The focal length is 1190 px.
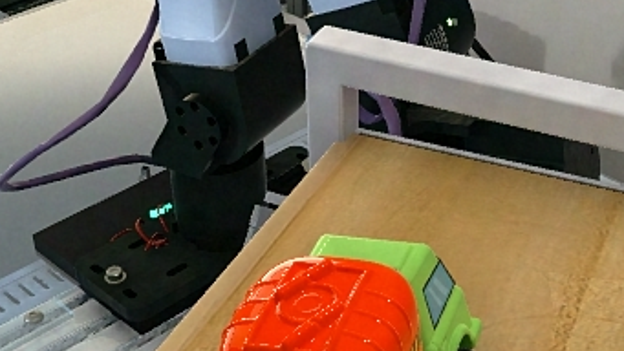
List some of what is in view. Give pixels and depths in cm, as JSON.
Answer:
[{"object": "toy car", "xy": [392, 320], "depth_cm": 16.8}]

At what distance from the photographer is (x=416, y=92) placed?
10.22 inches

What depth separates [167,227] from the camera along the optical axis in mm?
802

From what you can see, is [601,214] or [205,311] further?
[601,214]

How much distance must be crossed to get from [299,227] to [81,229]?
59.2cm

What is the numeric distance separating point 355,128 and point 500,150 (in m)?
0.355

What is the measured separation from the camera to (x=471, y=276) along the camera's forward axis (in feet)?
0.764

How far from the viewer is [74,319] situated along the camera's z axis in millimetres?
767

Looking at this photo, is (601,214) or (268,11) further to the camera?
(268,11)

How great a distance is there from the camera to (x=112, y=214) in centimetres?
83.3

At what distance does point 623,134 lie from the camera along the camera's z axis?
242 mm

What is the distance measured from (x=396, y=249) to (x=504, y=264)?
5.3 cm

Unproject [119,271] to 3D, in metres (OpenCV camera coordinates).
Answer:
(-0.121, 0.060, 0.753)

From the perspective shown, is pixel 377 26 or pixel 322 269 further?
pixel 377 26

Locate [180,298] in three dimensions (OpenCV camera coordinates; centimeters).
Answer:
(-8.3, 7.8, 75.5)

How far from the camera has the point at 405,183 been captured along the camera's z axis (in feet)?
0.857

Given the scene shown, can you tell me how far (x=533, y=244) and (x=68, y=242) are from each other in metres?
0.604

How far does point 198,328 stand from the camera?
0.223 meters
